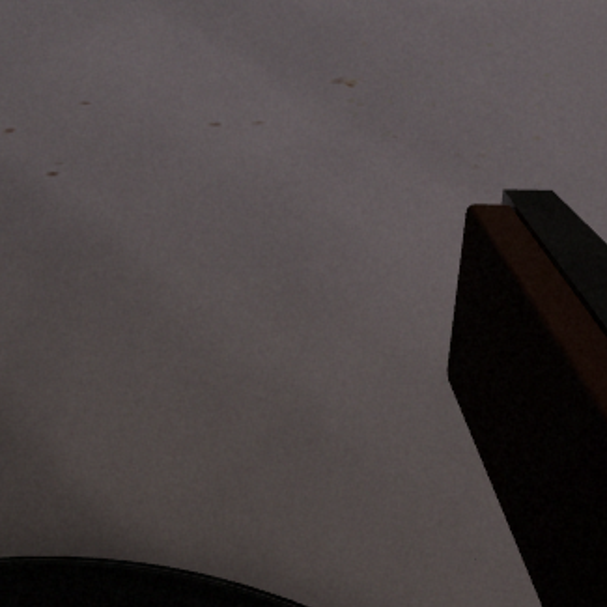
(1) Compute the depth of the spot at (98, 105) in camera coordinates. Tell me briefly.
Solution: The spot at (98, 105) is at a depth of 302 mm.
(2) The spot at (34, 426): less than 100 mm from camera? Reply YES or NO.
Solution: NO.
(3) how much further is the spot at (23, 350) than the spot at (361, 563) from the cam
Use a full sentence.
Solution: Behind the spot at (361, 563), at a greater camera distance, sits the spot at (23, 350), by 31 mm.
